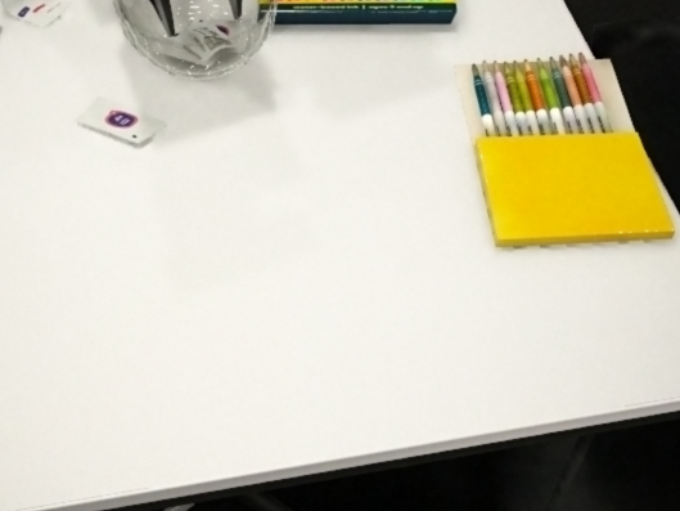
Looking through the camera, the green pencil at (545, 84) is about 30.8 inches away.
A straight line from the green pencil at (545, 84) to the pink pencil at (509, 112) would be 1.8 inches long.
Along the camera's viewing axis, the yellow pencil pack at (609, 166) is 28.6 inches out.
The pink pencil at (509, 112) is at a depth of 30.0 inches.
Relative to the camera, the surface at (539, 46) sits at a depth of 32.3 inches.
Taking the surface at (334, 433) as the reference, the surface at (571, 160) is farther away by 5.0 inches.
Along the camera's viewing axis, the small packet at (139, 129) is 29.3 inches out.
